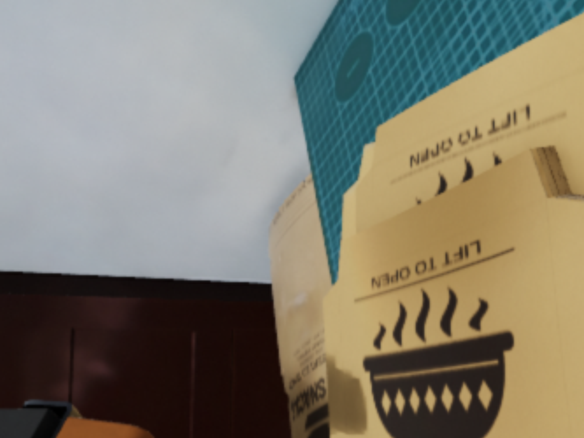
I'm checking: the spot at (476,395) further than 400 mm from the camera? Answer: Nope.
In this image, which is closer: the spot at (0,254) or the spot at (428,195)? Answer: The spot at (428,195) sits closer.
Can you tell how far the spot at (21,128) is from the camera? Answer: Roughly 631 mm.
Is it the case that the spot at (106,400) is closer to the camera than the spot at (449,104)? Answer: Nope.
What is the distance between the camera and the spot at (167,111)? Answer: The depth is 633 mm.
